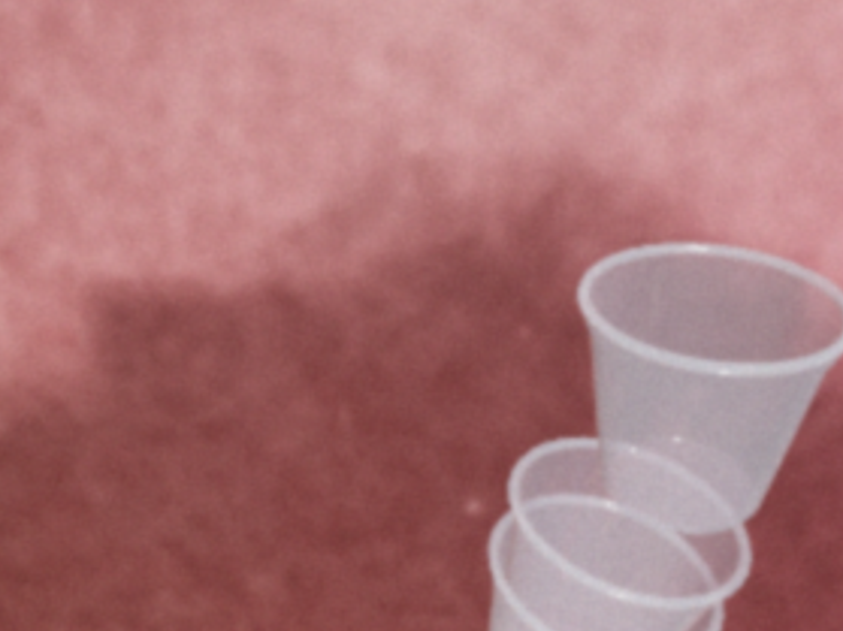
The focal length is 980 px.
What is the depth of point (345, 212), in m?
0.168
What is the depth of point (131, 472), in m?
0.190
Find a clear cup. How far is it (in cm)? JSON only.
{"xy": [732, 412], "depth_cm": 13.9}
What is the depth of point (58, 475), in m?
0.191
